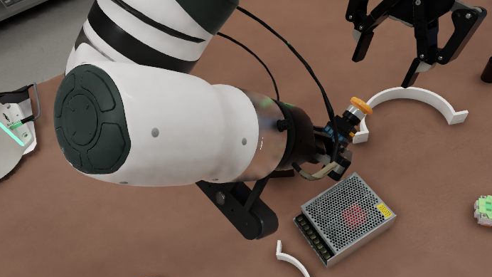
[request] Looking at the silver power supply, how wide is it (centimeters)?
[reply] 13.0 cm.
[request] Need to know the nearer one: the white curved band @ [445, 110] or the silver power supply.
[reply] The silver power supply.
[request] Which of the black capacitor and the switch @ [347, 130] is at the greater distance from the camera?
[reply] The black capacitor.
